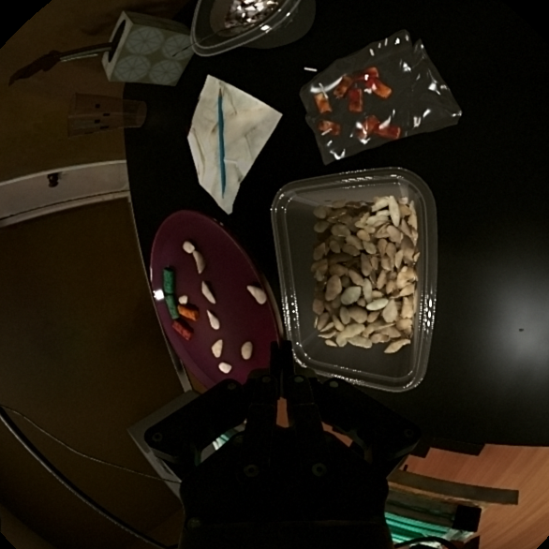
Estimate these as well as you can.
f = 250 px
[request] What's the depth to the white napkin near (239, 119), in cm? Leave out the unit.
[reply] 29.3
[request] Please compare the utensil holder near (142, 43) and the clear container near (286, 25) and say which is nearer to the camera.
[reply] clear container
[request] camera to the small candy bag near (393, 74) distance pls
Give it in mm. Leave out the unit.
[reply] 156
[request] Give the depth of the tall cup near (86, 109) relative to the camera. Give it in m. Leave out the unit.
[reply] 0.314
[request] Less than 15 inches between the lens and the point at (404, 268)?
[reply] yes
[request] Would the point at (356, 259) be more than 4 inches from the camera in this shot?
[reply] yes
